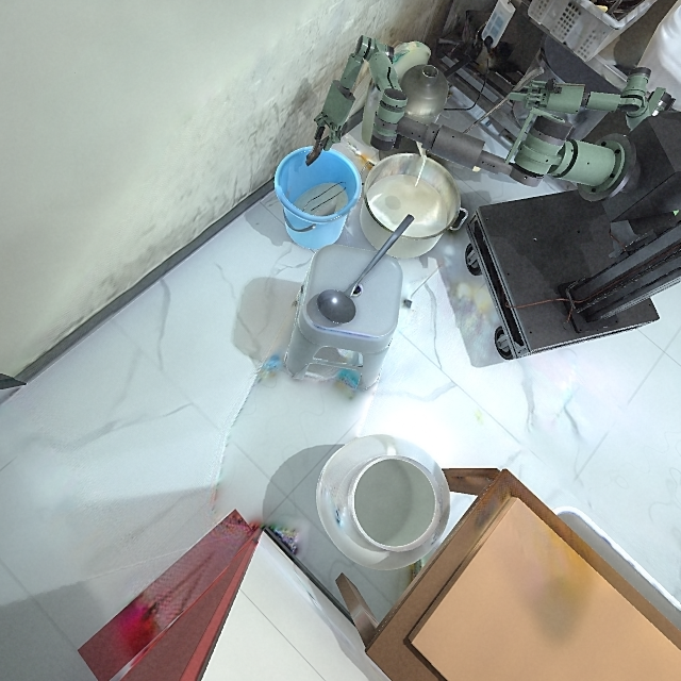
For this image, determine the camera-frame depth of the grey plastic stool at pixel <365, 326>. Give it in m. 1.34
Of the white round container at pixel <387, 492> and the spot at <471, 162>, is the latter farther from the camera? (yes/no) No
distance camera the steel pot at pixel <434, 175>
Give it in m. 1.97
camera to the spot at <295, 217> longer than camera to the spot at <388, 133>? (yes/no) Yes
